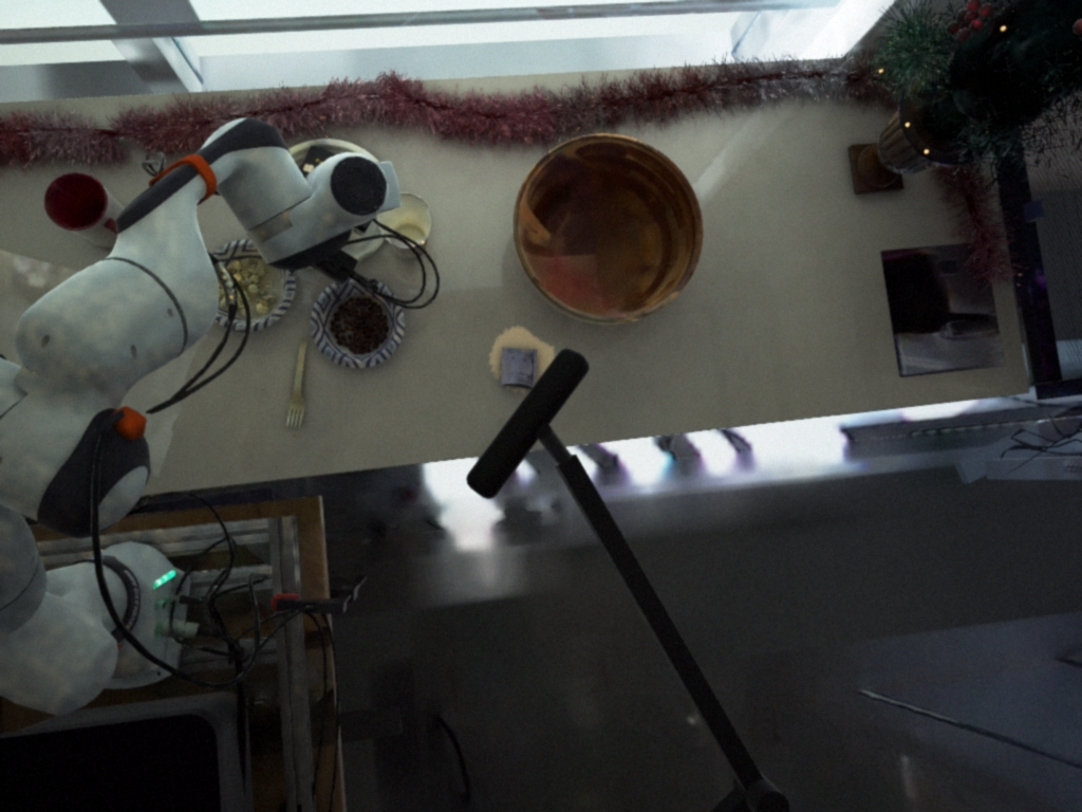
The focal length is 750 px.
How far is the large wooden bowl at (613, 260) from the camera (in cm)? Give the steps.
Real span ≈ 29.9 cm
Edge pixels: (577, 137), (637, 319)
Span in the image = sqrt((637 - 577)^2 + (319 - 137)^2) = 192 px
Distance = focal length * real span / span in the image = 750 * 29.9 / 192 = 116.8 cm
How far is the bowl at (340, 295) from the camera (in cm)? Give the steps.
Real span ≈ 14.7 cm
Edge pixels: (314, 304), (395, 350)
Span in the image = sqrt((395 - 314)^2 + (350 - 304)^2) = 93 px
Distance = focal length * real span / span in the image = 750 * 14.7 / 93 = 118.5 cm
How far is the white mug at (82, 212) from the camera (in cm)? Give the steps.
Real span ≈ 8.5 cm
Edge pixels: (73, 232), (98, 180)
Span in the image = sqrt((98 - 73)^2 + (232 - 180)^2) = 58 px
Distance = focal length * real span / span in the image = 750 * 8.5 / 58 = 109.9 cm
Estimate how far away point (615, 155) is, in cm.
122.0
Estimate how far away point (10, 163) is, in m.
1.19
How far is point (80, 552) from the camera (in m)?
1.19
